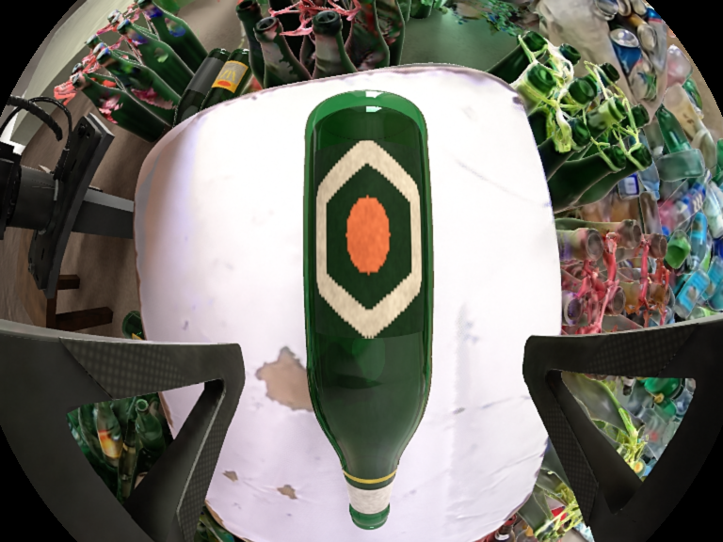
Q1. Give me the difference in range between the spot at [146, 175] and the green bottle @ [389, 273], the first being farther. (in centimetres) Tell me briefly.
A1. 6.7 centimeters, approximately.

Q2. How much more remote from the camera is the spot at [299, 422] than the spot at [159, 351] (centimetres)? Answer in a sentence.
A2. It's 13.1 centimeters deeper.

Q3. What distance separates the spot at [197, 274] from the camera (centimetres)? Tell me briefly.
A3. Roughly 17.1 centimeters from the viewpoint.

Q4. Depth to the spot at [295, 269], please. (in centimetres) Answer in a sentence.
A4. The depth is 17.0 centimeters.

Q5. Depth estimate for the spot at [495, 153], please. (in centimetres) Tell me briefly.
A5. Depth: 16.7 centimeters.

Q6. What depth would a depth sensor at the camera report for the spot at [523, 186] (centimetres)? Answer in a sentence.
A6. I'd estimate 16.7 centimeters.

